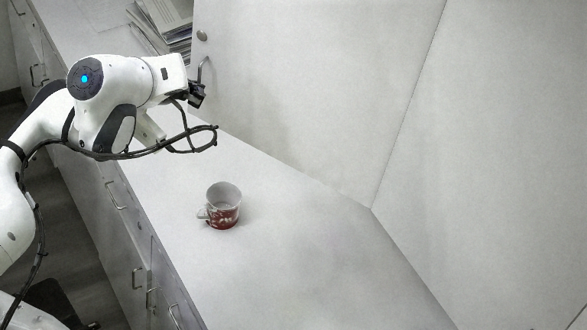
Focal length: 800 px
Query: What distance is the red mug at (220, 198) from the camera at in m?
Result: About 2.13 metres.
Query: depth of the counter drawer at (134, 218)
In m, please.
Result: About 2.22 metres.
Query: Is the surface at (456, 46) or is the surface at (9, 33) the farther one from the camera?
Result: The surface at (9, 33).
